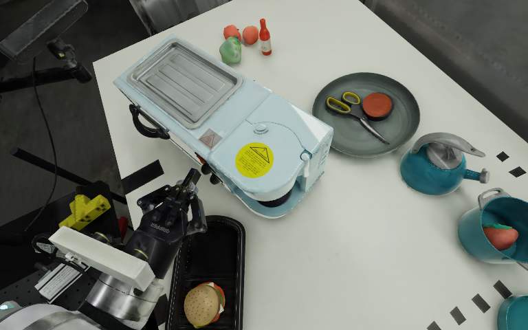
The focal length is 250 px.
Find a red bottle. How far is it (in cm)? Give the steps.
Location: (265, 34)
Opposite edges: (262, 18), (267, 55)
Apparent size = √((267 - 262)² + (55 - 18)²) = 37 px
Physical size ≈ 10.9 cm
Depth = focal length · physical size / apparent size = 250 · 10.9 / 37 = 73.6 cm
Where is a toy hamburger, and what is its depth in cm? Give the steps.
Location: (196, 312)
Opposite edges: (196, 286), (213, 321)
Apparent size = √((213 - 196)² + (321 - 286)²) = 39 px
Physical size ≈ 7.2 cm
Depth = focal length · physical size / apparent size = 250 · 7.2 / 39 = 46.2 cm
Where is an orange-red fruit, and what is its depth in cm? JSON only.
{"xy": [247, 34], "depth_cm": 79.9}
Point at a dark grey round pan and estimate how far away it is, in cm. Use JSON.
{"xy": [403, 119], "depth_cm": 63.4}
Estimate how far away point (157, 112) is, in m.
0.493
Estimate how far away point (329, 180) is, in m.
0.602
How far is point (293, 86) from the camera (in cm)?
73.5
